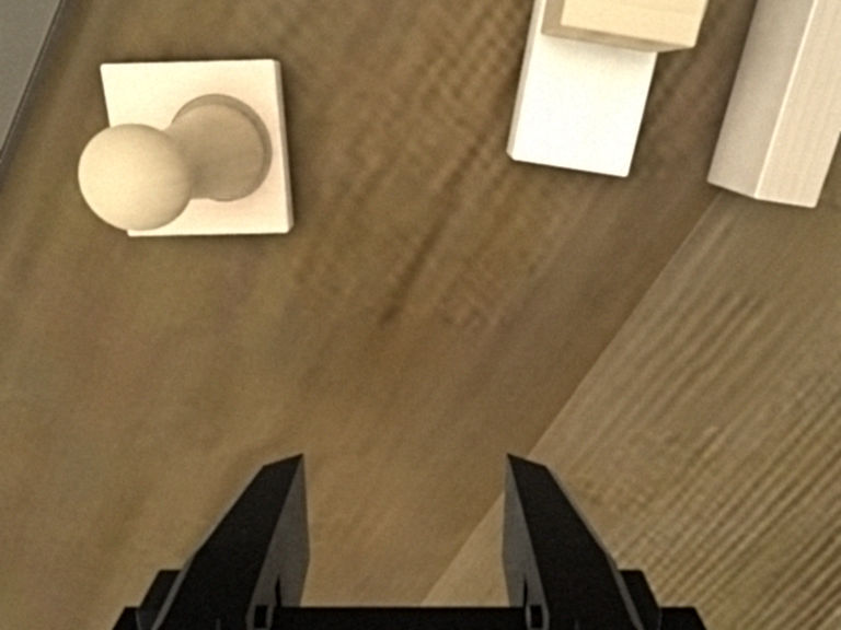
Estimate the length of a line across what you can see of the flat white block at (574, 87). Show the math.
Actual size ≈ 3.1 cm
Opposite edges: (520, 77), (644, 101)
Apparent size = √((644 - 520)² + (101 - 77)²) = 126 px
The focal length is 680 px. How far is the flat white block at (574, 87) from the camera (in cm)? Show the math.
Depth = focal length · actual size / apparent size = 680 · 3.1 / 126 = 16.7 cm
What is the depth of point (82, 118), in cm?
18.7
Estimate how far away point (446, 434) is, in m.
0.22
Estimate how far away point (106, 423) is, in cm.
21.7
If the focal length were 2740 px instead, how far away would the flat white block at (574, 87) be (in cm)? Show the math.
Depth = focal length · actual size / apparent size = 2740 · 3.1 / 126 = 67.4 cm
